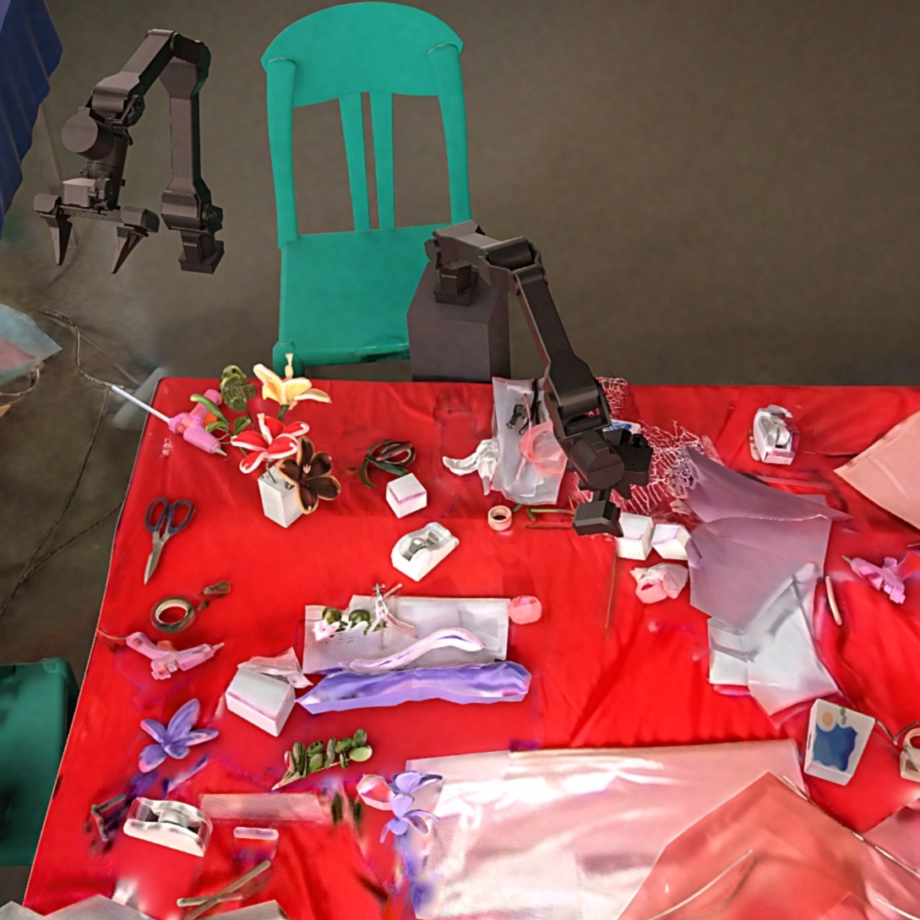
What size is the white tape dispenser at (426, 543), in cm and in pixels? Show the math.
True size ≈ 9.6 cm
Edges: (398, 570), (444, 528)
Size in pixels = √((444 - 398)² + (570 - 528)²) = 62 px
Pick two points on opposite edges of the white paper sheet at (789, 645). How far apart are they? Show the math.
True size ≈ 10.5 cm
Edges: (746, 655), (815, 640)
Size in pixels = √((815 - 746)² + (655 - 640)²) = 71 px
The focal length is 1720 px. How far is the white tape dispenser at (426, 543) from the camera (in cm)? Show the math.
Distance from the camera = focal length × true size / size in pixels = 1720 × 9.6 / 62 = 266.3 cm
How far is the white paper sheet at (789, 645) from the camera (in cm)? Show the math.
Distance from the camera = focal length × true size / size in pixels = 1720 × 10.5 / 71 = 254.4 cm
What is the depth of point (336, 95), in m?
3.277
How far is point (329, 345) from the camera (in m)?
3.150
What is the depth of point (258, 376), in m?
2.643
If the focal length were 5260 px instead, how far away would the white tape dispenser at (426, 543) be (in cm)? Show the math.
Distance from the camera = focal length × true size / size in pixels = 5260 × 9.6 / 62 = 814.5 cm
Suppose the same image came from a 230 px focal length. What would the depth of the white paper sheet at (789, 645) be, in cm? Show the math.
Distance from the camera = focal length × true size / size in pixels = 230 × 10.5 / 71 = 34.0 cm
